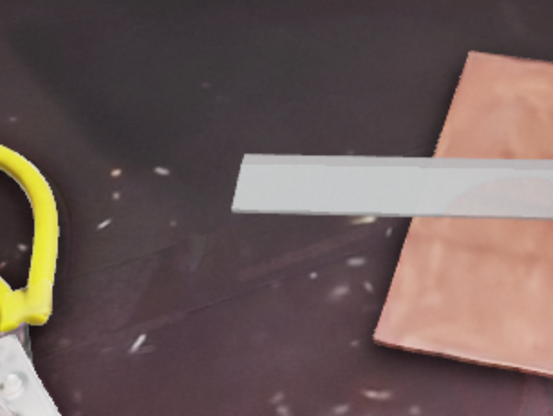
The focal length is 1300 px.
Prompt: camera to the translucent ruler seen at (297, 192) longer than camera to the spot at (33, 44)?
Response: No

Prompt: How much is the distance from the spot at (244, 295) to the scissors seen at (28, 398)? Report lengths in centimeters.
Response: 9 cm

Prompt: Depth to the scissors seen at (28, 398), please. Report lengths in centimeters.
Response: 46 cm

Prompt: What's the distance from my viewpoint to the spot at (244, 295)? Report lengths in centimeters.
Response: 49 cm

Prompt: I'd like to know the distance between the translucent ruler seen at (297, 192) and the spot at (33, 44). Report lengths in centimeters.
Response: 15 cm

Prompt: Is the spot at (203, 18) or the spot at (385, 290) the nearer one?
Response: The spot at (385, 290)

Prompt: how far is the spot at (532, 29) from the spot at (152, 113) in real life
Report lengths in centimeters.
Response: 16 cm

Prompt: What depth does the camera see the spot at (40, 17) at? Report lengths in centimeters.
Response: 59 cm

